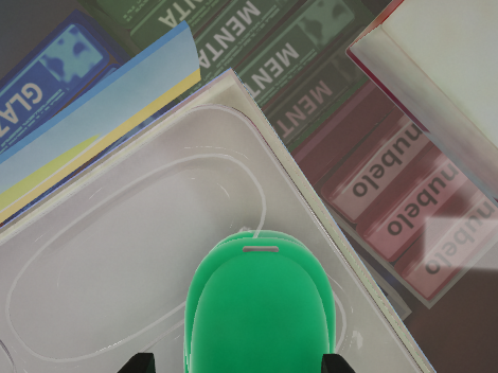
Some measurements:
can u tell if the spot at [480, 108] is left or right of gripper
right
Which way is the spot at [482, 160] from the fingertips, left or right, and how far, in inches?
right 1.7 inches
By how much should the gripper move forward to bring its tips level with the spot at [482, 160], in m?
0.017 meters
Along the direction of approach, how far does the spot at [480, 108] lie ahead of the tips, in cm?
0.5 centimeters
